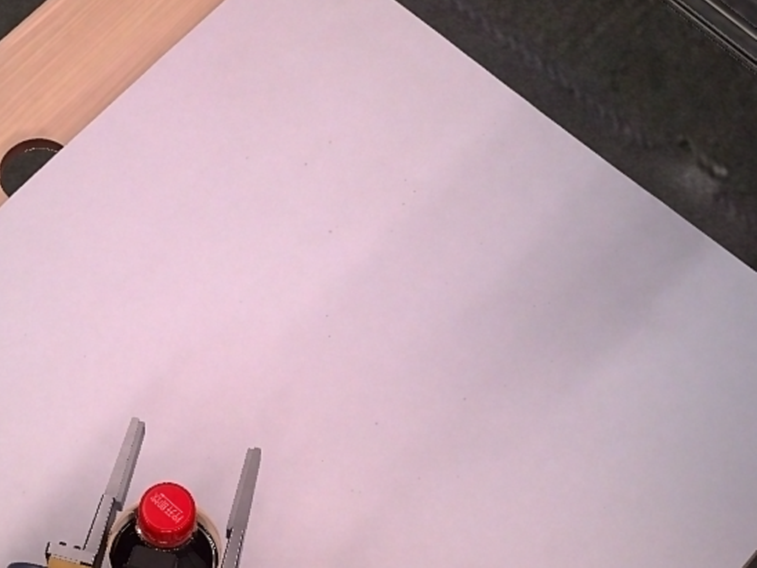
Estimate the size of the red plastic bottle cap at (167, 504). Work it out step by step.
Real span ≈ 3.1 cm
Opposite edges: (167, 482), (167, 541)
Span in the image = 541 − 482 = 59 px
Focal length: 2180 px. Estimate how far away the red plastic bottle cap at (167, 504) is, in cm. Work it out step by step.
Depth = focal length × real span / span in the image = 2180 × 3.1 / 59 = 114.5 cm
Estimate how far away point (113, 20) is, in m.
1.487
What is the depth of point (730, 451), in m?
1.337
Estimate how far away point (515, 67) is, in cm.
224.6
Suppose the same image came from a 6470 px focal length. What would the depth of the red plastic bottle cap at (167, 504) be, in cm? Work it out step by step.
Depth = focal length × real span / span in the image = 6470 × 3.1 / 59 = 339.9 cm
